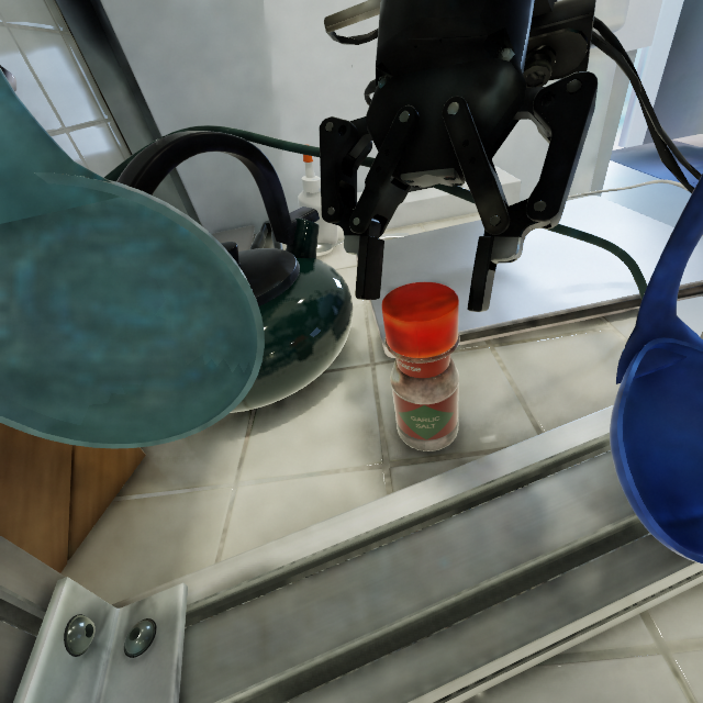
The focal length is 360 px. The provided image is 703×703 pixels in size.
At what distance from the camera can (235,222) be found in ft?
2.390

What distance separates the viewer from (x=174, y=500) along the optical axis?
10.42 inches

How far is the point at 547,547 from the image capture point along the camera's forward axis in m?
0.164

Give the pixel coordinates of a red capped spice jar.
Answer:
(424, 392)

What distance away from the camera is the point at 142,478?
0.286 meters

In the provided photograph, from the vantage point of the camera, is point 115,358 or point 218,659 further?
point 218,659

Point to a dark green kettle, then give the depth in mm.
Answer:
(322, 328), 293 mm

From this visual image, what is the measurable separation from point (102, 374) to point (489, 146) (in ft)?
0.623

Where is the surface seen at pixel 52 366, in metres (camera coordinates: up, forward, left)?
(-0.004, 0.097, 0.080)

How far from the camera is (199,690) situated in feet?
0.477

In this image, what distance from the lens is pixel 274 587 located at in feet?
0.601

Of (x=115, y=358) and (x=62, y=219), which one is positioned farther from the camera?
(x=115, y=358)

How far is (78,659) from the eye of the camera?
14.2cm

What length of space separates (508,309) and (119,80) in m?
0.682

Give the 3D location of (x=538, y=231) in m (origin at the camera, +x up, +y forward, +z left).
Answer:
(0.155, 0.466, -0.241)

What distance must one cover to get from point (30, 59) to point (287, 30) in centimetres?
34.7

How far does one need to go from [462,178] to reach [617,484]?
174mm

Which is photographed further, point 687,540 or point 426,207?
point 426,207

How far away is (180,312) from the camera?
0.363 ft
